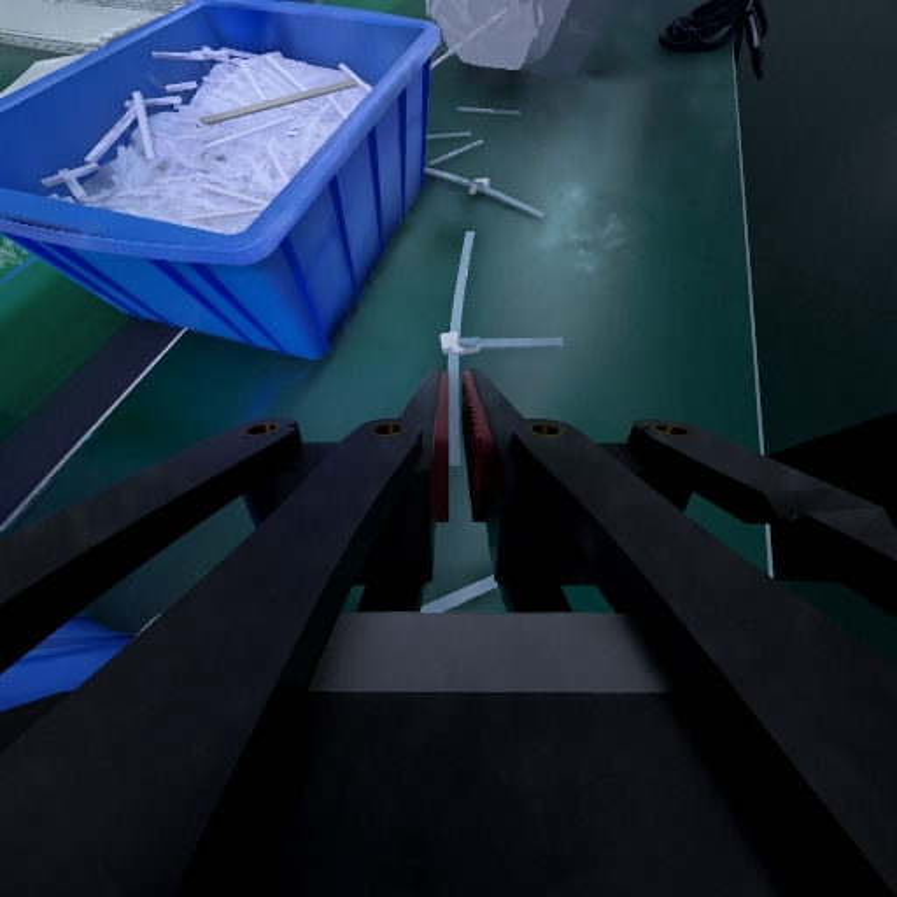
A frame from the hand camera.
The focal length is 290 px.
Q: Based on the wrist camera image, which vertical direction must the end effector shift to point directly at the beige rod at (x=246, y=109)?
up
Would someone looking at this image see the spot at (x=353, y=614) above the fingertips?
no
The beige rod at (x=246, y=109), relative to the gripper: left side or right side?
left
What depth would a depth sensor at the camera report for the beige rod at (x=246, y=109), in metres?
around 0.189 meters
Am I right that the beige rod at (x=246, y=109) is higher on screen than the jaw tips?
yes
